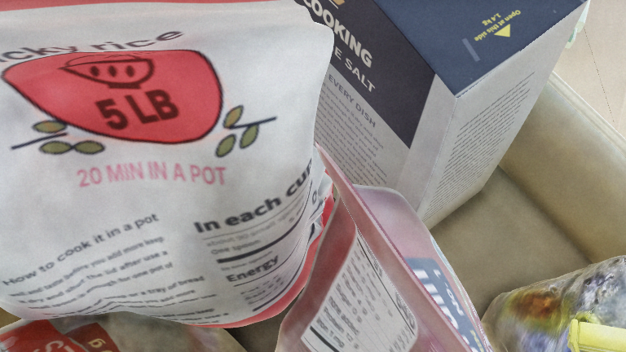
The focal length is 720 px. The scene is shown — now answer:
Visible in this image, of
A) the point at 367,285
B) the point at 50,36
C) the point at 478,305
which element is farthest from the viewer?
the point at 478,305

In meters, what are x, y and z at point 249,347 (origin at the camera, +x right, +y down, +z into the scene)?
(-0.034, 0.092, 0.383)

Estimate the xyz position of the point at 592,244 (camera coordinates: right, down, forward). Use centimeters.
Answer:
(15.7, 3.8, 40.2)

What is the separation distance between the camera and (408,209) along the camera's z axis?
26.4cm

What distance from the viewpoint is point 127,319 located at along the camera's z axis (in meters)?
0.33

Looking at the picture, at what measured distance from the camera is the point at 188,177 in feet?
0.92

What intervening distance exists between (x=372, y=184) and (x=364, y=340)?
0.403ft

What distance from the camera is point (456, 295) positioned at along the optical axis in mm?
249

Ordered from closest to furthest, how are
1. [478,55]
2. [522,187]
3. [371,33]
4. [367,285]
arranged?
[367,285] < [478,55] < [371,33] < [522,187]

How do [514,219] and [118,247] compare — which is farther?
[514,219]

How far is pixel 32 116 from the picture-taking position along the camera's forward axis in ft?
0.84

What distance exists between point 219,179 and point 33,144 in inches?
2.73

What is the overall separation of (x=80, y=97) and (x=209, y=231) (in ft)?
0.25

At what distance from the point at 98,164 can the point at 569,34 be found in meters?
0.20

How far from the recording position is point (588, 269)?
353mm

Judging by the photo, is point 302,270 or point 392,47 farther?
point 302,270

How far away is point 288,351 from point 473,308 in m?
0.08

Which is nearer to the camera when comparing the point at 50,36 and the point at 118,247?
the point at 50,36

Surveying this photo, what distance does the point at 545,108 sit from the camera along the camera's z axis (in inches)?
14.50

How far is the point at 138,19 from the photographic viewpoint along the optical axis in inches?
7.31

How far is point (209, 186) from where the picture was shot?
281 mm

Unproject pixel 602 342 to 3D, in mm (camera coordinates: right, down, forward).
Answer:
(117, 67, 288)

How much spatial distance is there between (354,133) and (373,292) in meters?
0.13
